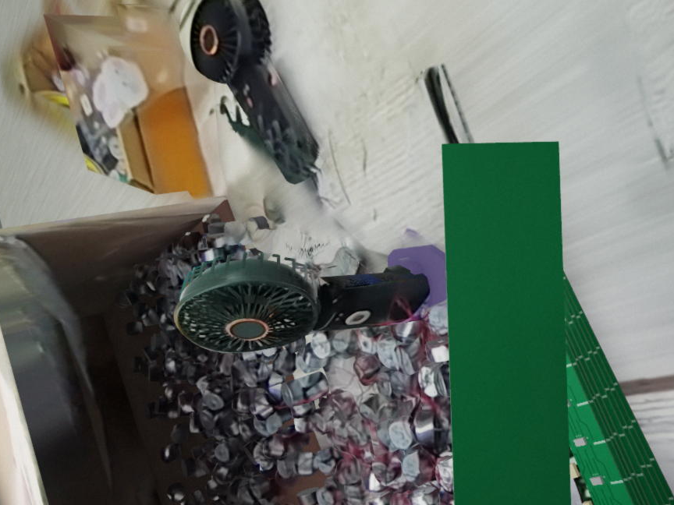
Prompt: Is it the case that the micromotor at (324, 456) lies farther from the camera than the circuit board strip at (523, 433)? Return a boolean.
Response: True

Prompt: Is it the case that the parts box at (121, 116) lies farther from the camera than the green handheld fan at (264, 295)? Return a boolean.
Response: True

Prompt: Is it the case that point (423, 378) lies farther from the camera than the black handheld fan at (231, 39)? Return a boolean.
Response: False

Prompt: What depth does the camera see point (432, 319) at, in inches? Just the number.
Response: 19

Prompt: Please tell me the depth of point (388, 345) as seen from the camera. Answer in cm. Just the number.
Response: 54

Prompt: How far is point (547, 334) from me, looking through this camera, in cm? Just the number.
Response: 18

